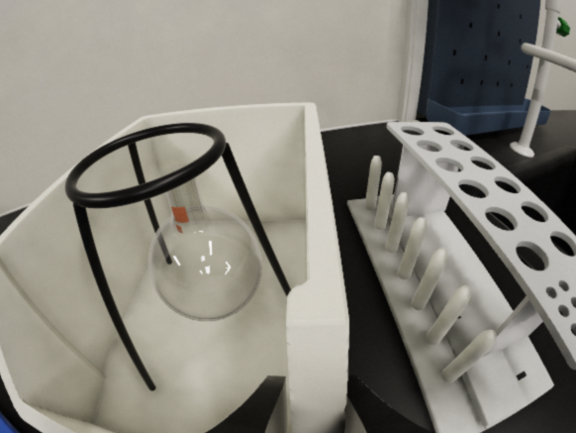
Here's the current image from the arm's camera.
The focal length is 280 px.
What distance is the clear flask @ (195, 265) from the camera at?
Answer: 0.145 m
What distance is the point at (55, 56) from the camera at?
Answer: 0.241 m
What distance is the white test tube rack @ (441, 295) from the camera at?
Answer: 0.188 m
